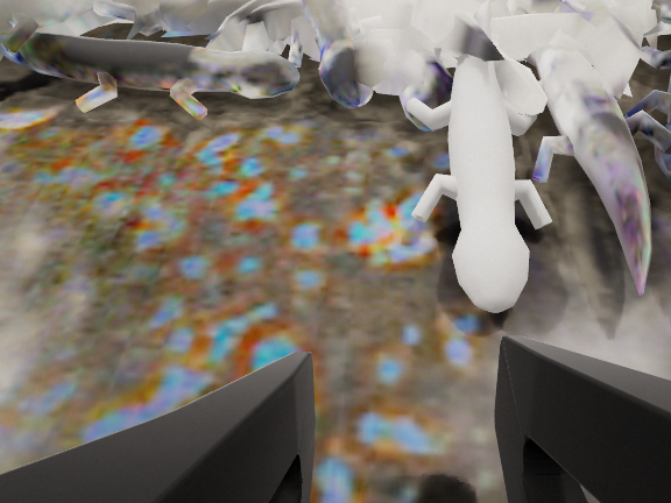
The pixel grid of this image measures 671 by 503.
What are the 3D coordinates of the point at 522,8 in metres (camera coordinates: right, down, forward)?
(0.050, -0.064, 0.145)

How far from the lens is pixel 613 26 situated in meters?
0.127

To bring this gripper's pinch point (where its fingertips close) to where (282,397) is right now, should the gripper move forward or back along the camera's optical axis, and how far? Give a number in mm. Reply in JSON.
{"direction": "back", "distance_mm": 23}

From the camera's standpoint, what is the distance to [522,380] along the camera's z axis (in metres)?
0.063

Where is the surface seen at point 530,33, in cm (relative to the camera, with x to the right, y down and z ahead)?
(4.8, -5.4, 13.5)

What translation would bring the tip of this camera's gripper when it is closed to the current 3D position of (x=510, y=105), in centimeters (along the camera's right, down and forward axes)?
(3.1, -5.3, 4.8)

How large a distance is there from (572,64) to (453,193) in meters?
0.047

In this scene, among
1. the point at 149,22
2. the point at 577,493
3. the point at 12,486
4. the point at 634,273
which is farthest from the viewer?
the point at 149,22

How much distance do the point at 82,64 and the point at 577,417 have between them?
0.146 metres

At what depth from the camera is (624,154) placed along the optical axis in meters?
0.105

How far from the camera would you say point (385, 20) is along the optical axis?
0.467ft

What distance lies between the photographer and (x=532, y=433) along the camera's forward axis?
0.193ft

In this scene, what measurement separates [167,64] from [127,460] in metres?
0.128

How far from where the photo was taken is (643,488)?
36mm

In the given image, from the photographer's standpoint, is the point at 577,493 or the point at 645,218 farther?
the point at 645,218

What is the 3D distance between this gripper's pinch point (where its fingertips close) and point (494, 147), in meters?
0.057

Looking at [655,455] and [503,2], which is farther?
[503,2]

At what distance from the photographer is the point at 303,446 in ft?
0.227

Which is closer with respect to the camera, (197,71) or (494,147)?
(494,147)

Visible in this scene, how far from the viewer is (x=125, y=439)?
0.127 ft

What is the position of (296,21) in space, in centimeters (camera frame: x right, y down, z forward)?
(-1.0, -6.2, 15.1)

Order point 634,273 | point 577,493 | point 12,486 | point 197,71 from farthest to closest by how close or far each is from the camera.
point 197,71 → point 634,273 → point 577,493 → point 12,486

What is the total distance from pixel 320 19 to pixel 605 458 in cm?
13.2

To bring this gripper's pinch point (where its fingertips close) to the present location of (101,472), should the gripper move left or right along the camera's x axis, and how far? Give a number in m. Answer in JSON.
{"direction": "left", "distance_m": 0.023}

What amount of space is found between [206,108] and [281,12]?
0.111 ft

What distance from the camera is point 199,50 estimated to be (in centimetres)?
14.5

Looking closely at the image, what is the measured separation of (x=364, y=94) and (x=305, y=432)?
9.2 centimetres
